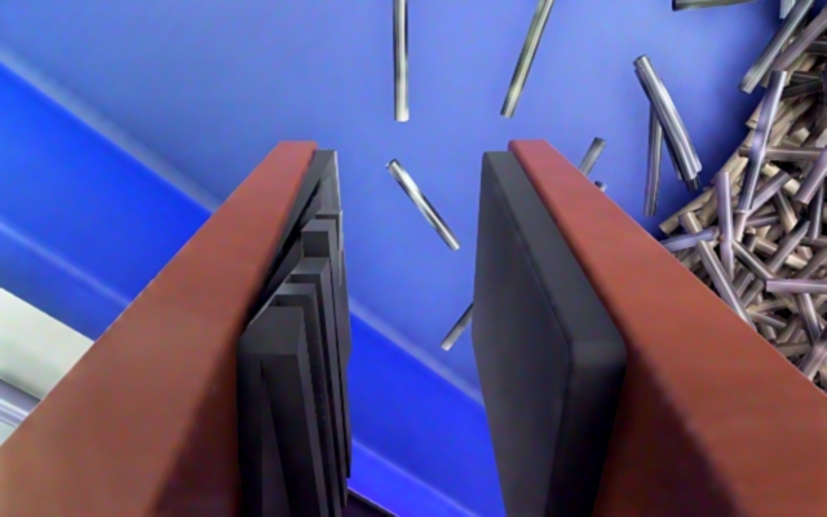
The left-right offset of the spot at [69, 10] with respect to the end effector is 6 cm left.
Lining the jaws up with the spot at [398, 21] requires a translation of 0 cm left and 2 cm up.
